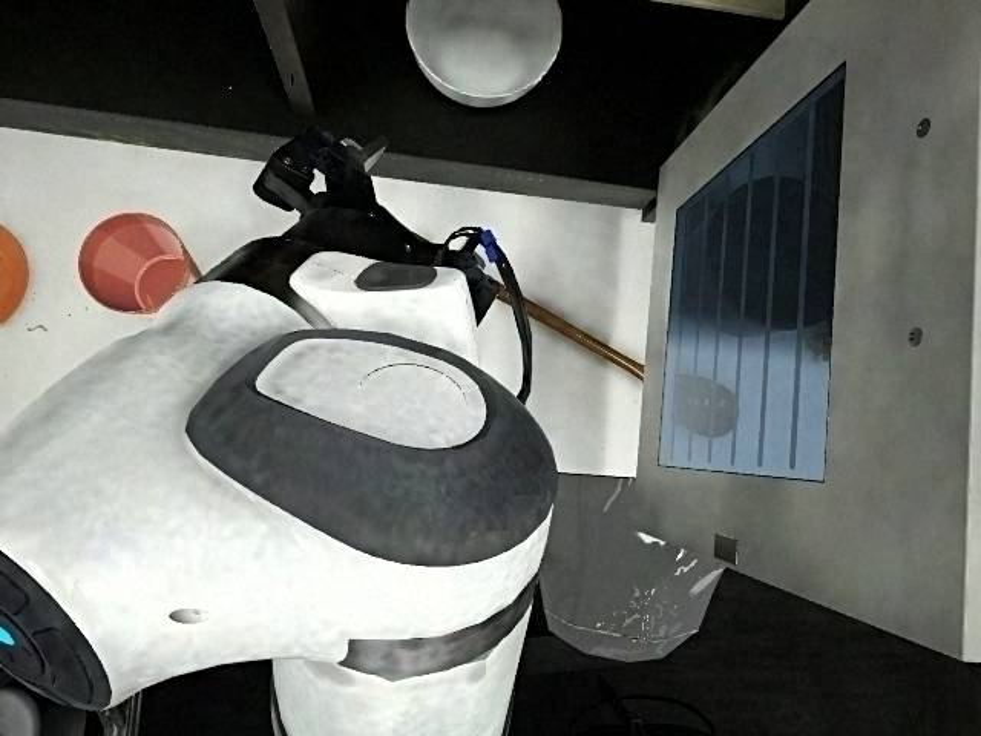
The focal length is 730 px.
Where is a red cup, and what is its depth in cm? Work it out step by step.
Position in the image: (112, 269)
Edge pixels: (94, 298), (173, 230)
Apparent size = √((173 − 94)² + (298 − 230)²) = 104 px
Physical size ≈ 7.5 cm
Distance from the camera = focal length × physical size ÷ apparent size = 730 × 7.5 ÷ 104 = 52.6 cm
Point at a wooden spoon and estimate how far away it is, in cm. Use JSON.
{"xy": [598, 348], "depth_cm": 63.5}
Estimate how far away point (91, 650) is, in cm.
18.6
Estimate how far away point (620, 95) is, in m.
0.591
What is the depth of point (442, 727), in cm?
24.1
